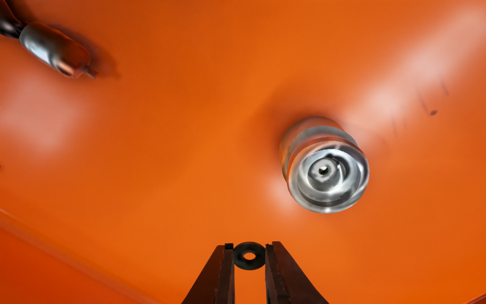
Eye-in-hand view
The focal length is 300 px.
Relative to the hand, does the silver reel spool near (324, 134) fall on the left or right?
I'd say right.
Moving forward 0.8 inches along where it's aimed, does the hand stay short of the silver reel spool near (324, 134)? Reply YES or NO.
YES
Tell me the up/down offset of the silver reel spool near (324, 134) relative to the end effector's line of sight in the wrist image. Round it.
Moving 1 inch up aligns it.
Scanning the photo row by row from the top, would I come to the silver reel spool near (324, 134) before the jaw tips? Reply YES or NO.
YES.
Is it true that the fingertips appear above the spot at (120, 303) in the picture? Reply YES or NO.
YES.
